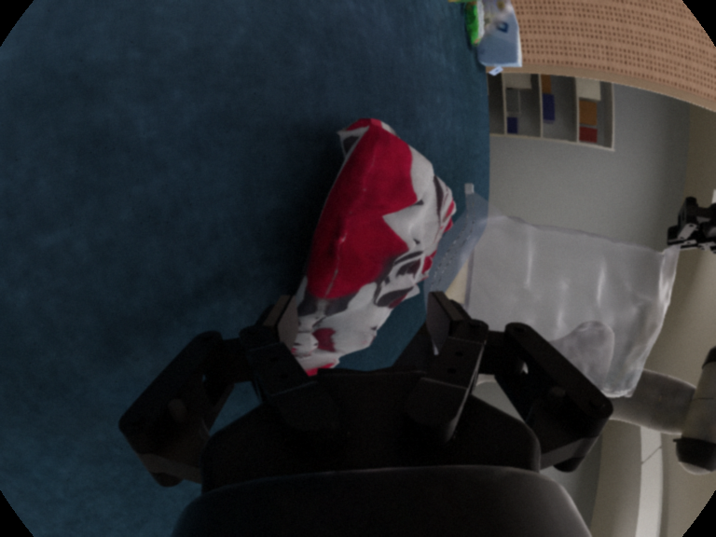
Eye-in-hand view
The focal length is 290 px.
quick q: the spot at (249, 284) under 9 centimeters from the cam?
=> No.
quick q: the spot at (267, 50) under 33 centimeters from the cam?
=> Yes.
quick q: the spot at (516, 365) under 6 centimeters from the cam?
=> No.
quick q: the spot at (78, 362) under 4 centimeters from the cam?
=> No.
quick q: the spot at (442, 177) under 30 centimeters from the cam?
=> No.
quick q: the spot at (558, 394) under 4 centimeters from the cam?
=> No.
